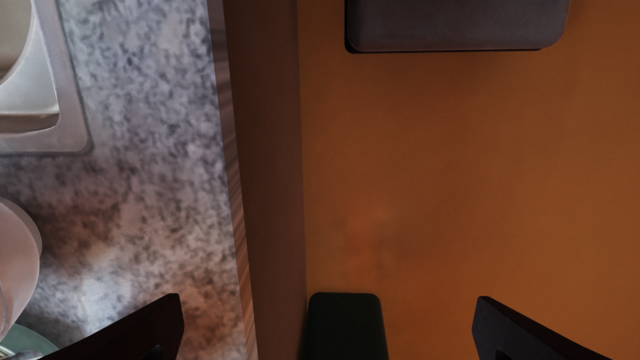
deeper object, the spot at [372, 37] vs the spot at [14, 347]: The spot at [372, 37]
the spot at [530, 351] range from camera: 8.1 centimetres
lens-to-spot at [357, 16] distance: 78.4 centimetres
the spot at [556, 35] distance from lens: 77.1 centimetres
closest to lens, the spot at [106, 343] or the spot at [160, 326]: The spot at [106, 343]
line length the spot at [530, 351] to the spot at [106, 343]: 9.2 centimetres
